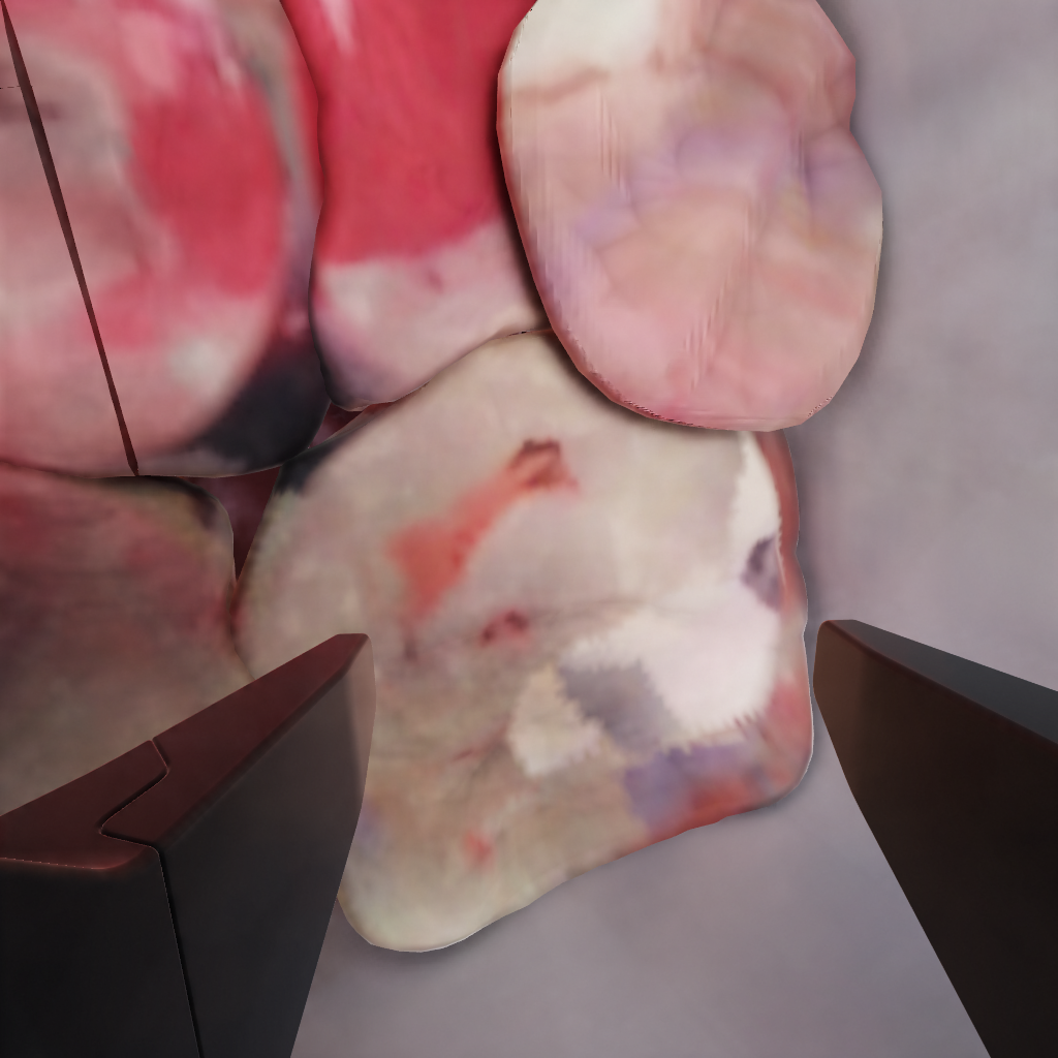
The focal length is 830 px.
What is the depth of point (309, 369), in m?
0.200
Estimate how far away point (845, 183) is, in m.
0.208
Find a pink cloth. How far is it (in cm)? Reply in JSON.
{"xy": [729, 130], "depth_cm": 19.2}
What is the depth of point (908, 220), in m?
0.202
